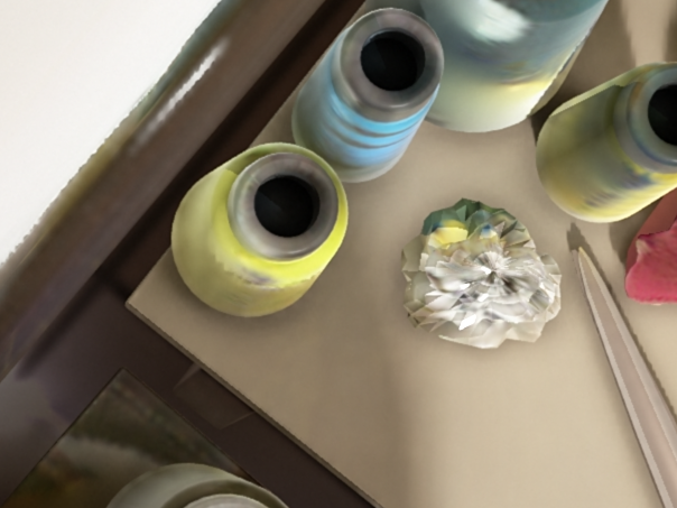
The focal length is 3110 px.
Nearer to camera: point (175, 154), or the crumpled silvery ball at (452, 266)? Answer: The crumpled silvery ball at (452, 266)
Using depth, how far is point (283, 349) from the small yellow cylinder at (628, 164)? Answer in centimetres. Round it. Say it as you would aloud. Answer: Seventeen centimetres
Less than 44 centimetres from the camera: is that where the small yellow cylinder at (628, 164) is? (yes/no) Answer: No
